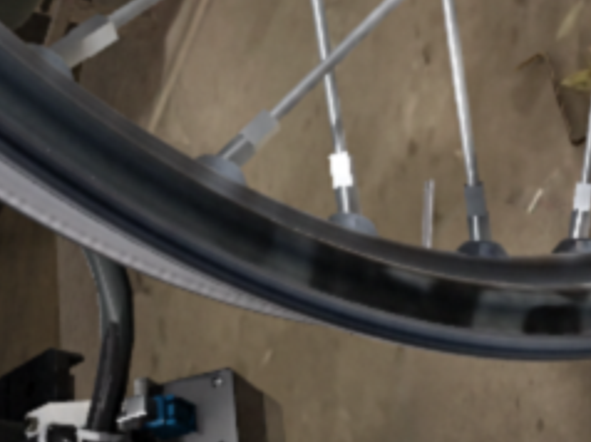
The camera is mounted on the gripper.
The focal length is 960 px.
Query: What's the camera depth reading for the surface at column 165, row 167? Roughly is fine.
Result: 19 centimeters
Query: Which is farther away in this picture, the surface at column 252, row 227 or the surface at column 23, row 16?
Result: The surface at column 23, row 16
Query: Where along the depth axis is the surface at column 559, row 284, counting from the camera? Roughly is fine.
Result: 24 centimeters
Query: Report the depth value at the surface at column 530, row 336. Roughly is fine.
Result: 23 centimeters
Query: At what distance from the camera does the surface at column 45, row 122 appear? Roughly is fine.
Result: 17 centimeters
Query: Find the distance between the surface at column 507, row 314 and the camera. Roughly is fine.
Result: 22 centimeters
